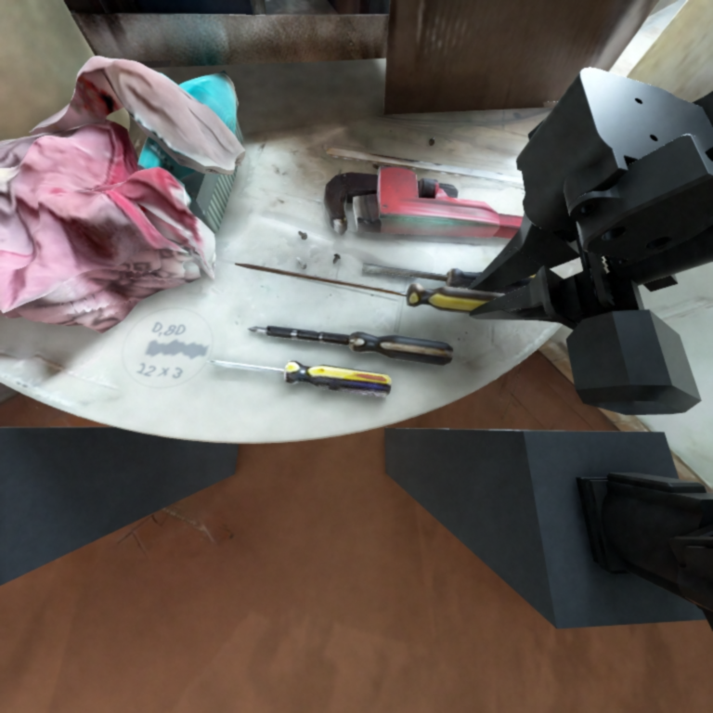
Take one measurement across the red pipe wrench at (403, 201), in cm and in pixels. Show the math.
Physical size ≈ 16.7 cm
Edges: (324, 200), (487, 203)
Size in the image = √((487 − 324)² + (203 − 200)²) = 163 px
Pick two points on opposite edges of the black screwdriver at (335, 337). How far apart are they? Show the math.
Physical size ≈ 17.3 cm
Edges: (253, 326), (452, 355)
Size in the image = √((452 − 253)² + (355 − 326)²) = 201 px
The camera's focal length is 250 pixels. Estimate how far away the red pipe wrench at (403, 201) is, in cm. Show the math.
Depth = focal length × physical size ÷ size in the image = 250 × 16.7 ÷ 163 = 25.6 cm
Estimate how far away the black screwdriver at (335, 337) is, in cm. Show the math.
Depth = focal length × physical size ÷ size in the image = 250 × 17.3 ÷ 201 = 21.5 cm
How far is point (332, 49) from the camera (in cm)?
24.5
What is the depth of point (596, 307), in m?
0.133
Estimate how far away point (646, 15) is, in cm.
27.6
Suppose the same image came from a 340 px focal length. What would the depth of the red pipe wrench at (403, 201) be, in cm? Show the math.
Depth = focal length × physical size ÷ size in the image = 340 × 16.7 ÷ 163 = 34.8 cm
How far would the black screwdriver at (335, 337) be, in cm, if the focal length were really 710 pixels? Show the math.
Depth = focal length × physical size ÷ size in the image = 710 × 17.3 ÷ 201 = 61.1 cm
